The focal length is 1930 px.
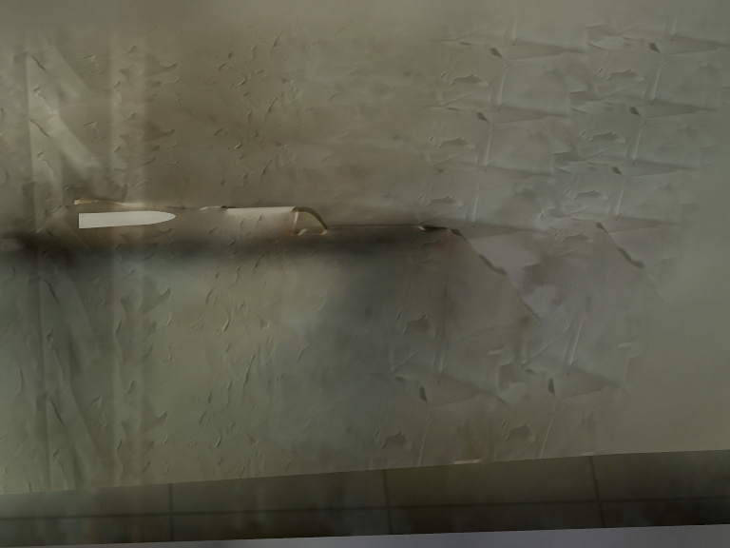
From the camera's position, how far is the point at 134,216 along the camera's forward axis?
3.04m

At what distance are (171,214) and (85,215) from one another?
0.14 m

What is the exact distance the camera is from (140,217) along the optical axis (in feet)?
9.97

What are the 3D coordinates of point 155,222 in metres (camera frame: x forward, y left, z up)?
(3.057, 0.332, 0.082)

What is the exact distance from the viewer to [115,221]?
3038 millimetres

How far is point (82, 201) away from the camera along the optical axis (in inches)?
117.76

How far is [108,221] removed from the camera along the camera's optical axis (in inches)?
119.53

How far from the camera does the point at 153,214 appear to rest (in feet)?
9.98

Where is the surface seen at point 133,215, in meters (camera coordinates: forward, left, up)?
(3.035, 0.364, 0.092)

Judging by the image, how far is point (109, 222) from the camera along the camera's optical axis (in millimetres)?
3038

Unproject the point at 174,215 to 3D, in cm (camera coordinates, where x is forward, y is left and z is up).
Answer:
(305.2, 30.1, 9.2)

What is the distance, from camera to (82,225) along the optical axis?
9.956ft

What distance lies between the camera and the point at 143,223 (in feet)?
10.02
